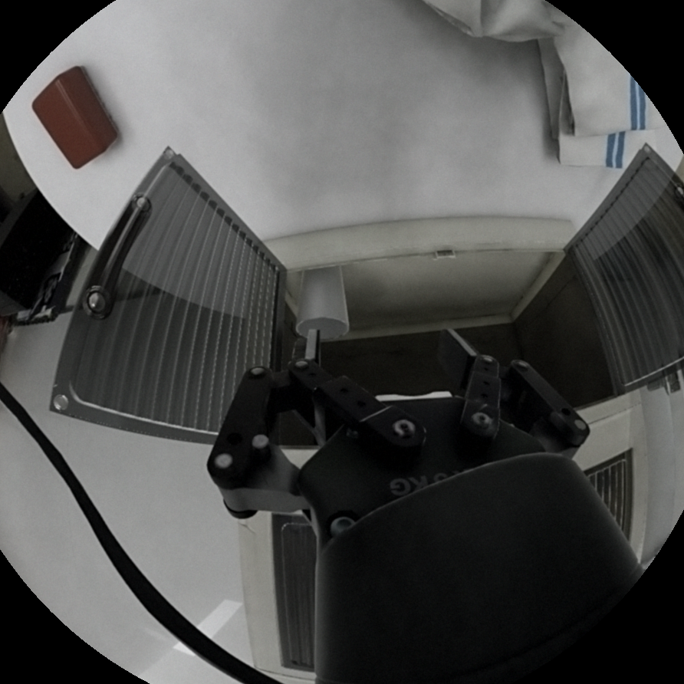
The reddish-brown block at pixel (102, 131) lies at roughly 4.7 inches from the camera.
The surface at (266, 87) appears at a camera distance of 5.7 inches.
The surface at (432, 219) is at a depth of 11.8 inches.
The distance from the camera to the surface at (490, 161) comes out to 8.5 inches.
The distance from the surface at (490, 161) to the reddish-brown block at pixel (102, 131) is 15.1 inches.
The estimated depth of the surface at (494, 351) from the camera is 20.1 inches.
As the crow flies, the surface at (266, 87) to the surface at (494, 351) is 22.5 inches.
